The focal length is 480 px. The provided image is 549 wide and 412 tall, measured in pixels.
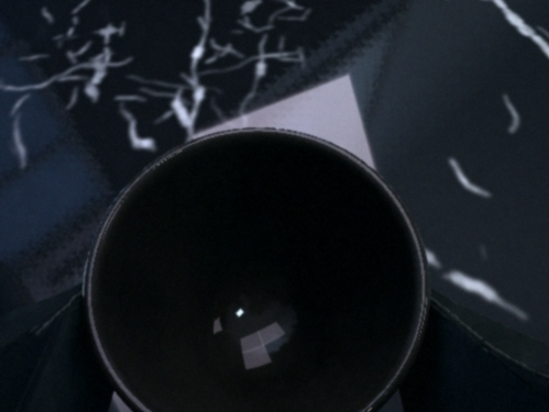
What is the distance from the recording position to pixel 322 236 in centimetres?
15.3

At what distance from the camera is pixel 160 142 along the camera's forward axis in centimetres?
23.5

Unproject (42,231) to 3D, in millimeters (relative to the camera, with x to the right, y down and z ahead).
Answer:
(-105, 11, 211)

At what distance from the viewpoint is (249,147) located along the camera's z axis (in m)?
0.131

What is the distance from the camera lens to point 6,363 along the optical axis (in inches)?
3.07

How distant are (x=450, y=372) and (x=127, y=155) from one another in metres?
0.180

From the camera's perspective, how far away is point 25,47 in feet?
0.866

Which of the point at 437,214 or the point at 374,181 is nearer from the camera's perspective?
the point at 374,181

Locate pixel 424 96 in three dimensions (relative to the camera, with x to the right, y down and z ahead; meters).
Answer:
(0.078, -0.058, 0.250)

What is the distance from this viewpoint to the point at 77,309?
0.341 ft

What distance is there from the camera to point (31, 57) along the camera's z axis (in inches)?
10.25

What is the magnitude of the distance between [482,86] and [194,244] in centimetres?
18.6

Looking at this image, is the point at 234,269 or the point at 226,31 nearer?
the point at 234,269

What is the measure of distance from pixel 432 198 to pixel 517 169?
0.045 meters

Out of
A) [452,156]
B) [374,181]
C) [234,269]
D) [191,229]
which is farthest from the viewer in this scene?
[452,156]

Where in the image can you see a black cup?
(193, 270)

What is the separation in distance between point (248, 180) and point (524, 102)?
0.179 meters

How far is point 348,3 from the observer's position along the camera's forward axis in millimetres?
283
